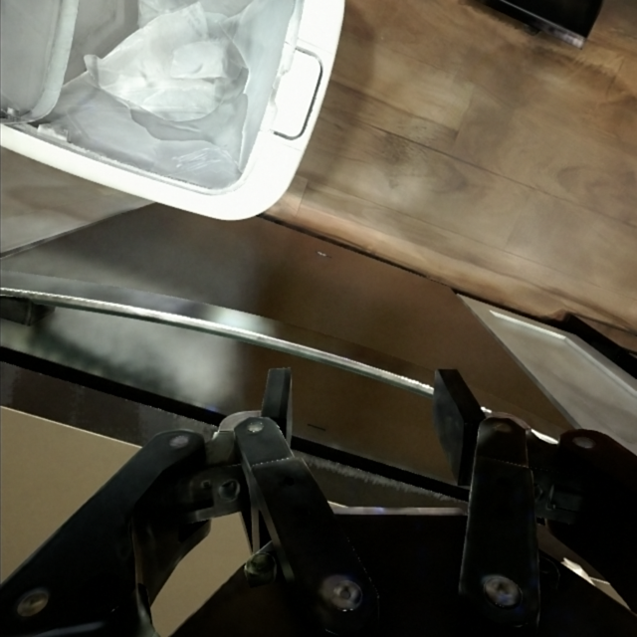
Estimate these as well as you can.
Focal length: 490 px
left/right + up/down from the gripper's centerline to the surface at (166, 611)
(in inches)
Answer: 4.3 inches to the left; 7.4 inches down.
Please estimate how far the surface at (137, 360) lies ahead of the gripper tips along its pointing axis. (in inches)
Answer: 6.4 inches.
Tool tip moves 1 inch along its heading. Still short of the surface at (166, 611) afterwards? True or false?
Answer: True.
What is the remaining forward travel for the fingers to reach the surface at (7, 352) in inches?
Answer: 5.1 inches.
